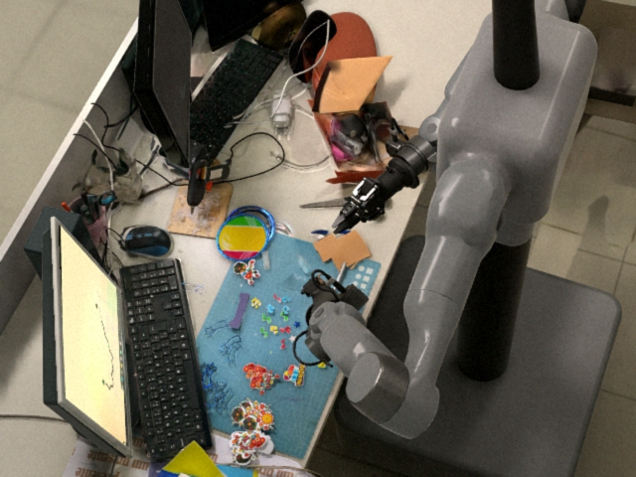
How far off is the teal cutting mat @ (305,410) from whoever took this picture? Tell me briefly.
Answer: In this image, the depth of the teal cutting mat @ (305,410) is roughly 2.27 m.
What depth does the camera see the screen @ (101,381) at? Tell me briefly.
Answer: In camera coordinates, the screen @ (101,381) has a depth of 2.11 m.
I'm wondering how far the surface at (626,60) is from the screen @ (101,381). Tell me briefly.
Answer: The 3D distance between the screen @ (101,381) and the surface at (626,60) comes to 1.67 m.
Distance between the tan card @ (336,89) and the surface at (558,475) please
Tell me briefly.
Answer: Measured in 3D, the distance from the tan card @ (336,89) to the surface at (558,475) is 1.02 m.
